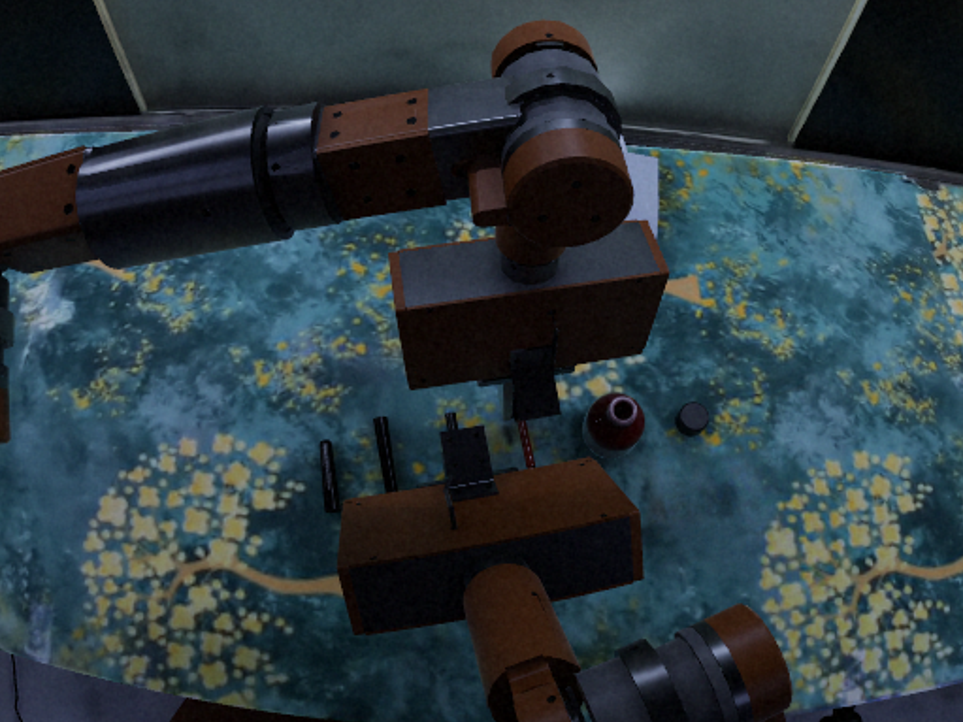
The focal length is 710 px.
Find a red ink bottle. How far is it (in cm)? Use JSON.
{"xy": [617, 410], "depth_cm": 51.8}
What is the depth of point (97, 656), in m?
0.428
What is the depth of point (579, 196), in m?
0.244
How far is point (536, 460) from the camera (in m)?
0.531
